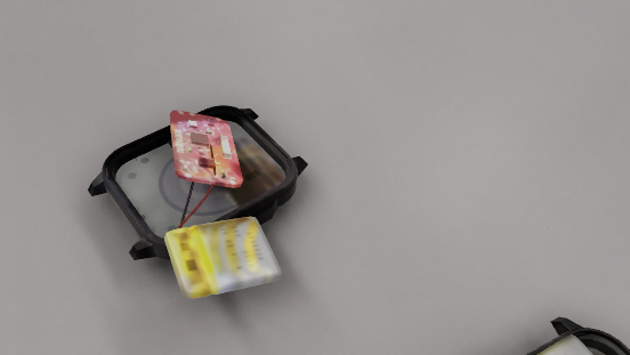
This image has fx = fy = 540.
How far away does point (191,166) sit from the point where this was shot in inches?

4.9 inches

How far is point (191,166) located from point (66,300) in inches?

1.6 inches

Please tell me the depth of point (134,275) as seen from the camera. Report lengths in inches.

4.9 inches

